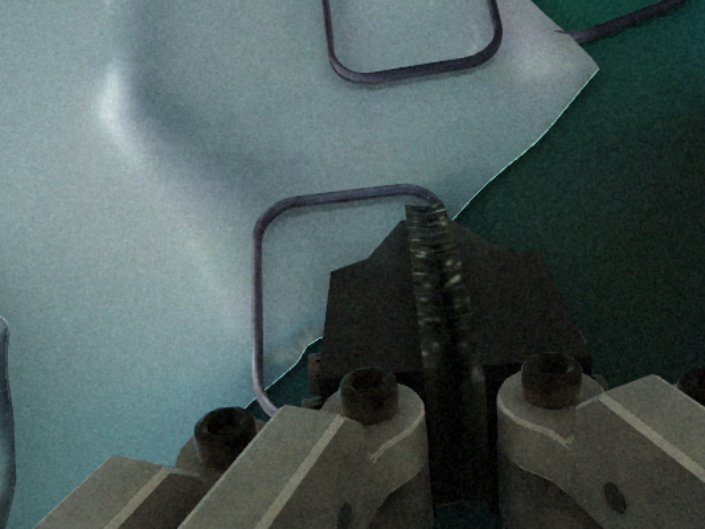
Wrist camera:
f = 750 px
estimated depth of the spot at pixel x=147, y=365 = 13 cm
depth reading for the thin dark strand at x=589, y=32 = 15 cm
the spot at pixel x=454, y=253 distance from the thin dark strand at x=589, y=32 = 8 cm
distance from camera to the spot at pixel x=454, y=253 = 10 cm
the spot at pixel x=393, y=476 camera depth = 7 cm
